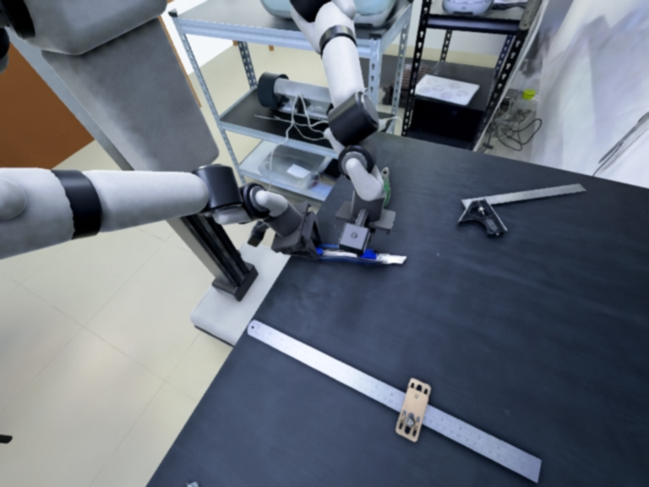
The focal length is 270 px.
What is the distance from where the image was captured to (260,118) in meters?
1.504

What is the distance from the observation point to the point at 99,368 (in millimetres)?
1279

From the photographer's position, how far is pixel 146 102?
1.524ft

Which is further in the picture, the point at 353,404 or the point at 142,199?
the point at 353,404

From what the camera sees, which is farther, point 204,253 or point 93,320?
point 93,320

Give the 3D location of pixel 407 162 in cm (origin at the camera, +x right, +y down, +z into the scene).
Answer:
(22.6, -22.0, 73.7)

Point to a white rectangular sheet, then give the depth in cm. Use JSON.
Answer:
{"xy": [458, 92], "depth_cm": 140.6}

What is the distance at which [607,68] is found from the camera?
1217 mm

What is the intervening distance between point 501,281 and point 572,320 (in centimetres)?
12.2

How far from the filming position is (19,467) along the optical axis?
1081mm

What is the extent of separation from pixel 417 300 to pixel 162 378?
1268 mm

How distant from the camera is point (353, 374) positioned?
44.3cm

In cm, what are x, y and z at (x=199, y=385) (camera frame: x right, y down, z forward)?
(-55.9, 63.4, 120.7)

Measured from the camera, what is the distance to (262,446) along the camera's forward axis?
406mm

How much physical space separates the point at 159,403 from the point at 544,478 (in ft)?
4.441

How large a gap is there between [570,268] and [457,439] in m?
0.401

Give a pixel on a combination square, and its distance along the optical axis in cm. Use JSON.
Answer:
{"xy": [492, 221], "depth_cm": 59.1}

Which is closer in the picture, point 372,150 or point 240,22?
point 372,150

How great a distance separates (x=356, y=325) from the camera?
0.498m
